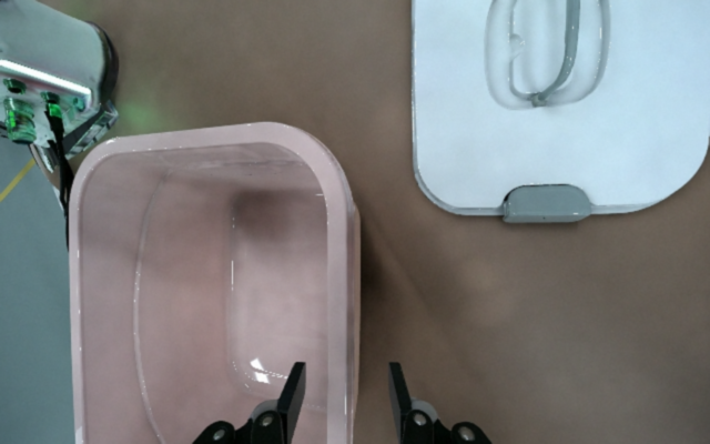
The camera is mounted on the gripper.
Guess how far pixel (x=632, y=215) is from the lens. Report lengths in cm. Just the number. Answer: 20.1
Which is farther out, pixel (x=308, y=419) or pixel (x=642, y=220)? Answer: pixel (x=308, y=419)
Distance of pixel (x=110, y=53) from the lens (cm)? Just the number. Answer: 34.4
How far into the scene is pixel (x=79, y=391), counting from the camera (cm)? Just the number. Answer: 17.6
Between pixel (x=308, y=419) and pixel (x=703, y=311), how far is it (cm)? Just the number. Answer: 41.0
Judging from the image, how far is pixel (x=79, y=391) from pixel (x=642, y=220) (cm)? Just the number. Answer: 51.6
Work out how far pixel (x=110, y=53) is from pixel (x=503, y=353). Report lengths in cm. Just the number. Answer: 69.9
